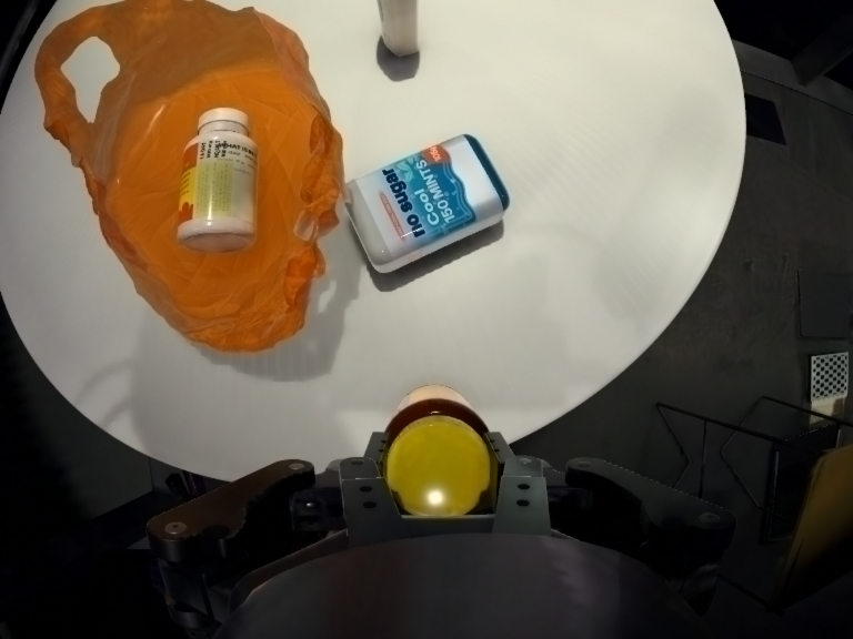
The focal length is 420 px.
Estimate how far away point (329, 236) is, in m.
0.29
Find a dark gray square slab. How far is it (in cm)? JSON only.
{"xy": [810, 284], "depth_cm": 127.6}
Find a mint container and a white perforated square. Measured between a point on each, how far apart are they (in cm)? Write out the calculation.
Mint container: at (402, 210), depth ≈ 24.3 cm
White perforated square: at (816, 387), depth ≈ 123.4 cm
Gap in the image plane ≈ 171.2 cm
Depth gap = 123.4 - 24.3 = 99.1 cm
Total distance = √(gap in the image plane² + depth gap²) = √(171.2² + 99.1²) = 197.8 cm
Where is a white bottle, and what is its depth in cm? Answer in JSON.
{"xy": [226, 155], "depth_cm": 23.7}
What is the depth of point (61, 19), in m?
0.32
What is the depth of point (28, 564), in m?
0.61
